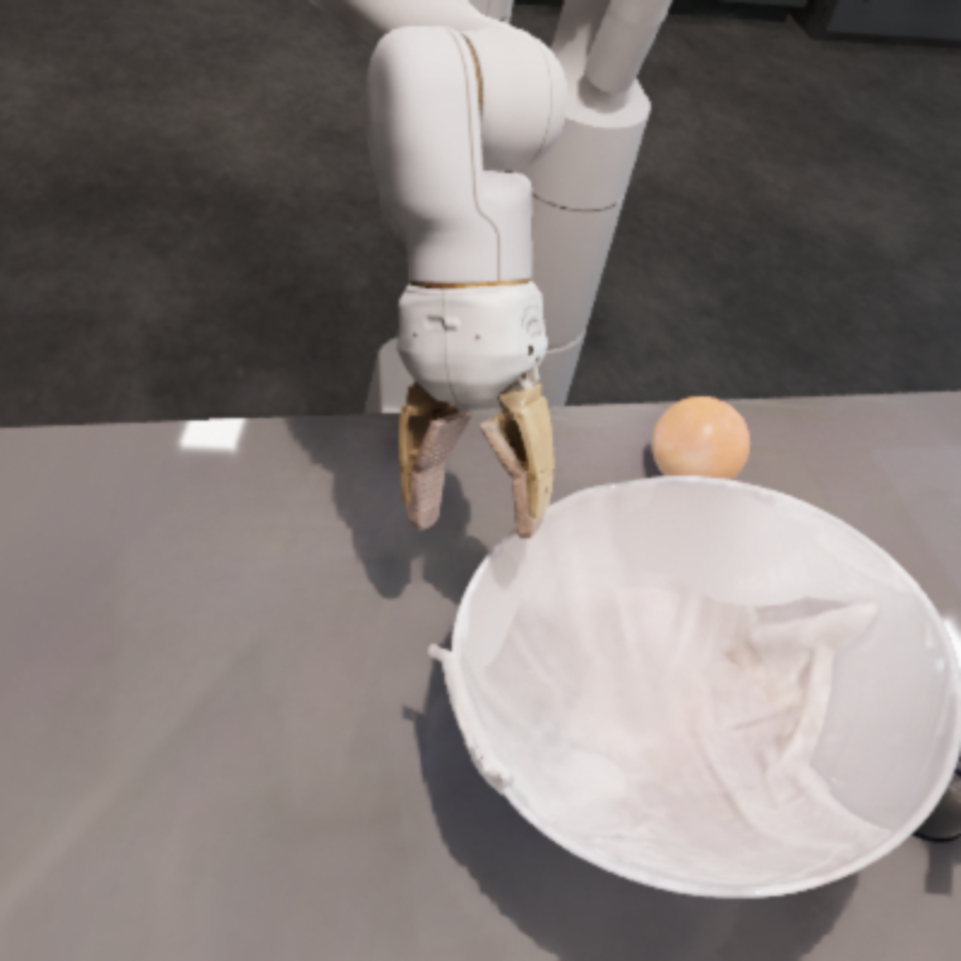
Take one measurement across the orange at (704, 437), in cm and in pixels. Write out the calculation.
Physical size ≈ 8.3 cm
Edges: (653, 433), (749, 441)
Size in the image = √((749 − 653)² + (441 − 433)²) = 96 px
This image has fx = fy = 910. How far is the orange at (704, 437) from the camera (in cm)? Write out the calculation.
Distance = focal length × physical size ÷ size in the image = 910 × 8.3 ÷ 96 = 78.7 cm
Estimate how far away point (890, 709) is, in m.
0.594
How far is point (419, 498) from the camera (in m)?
0.634
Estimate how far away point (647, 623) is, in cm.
71.1
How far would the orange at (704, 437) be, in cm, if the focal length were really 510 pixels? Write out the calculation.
Distance = focal length × physical size ÷ size in the image = 510 × 8.3 ÷ 96 = 44.1 cm
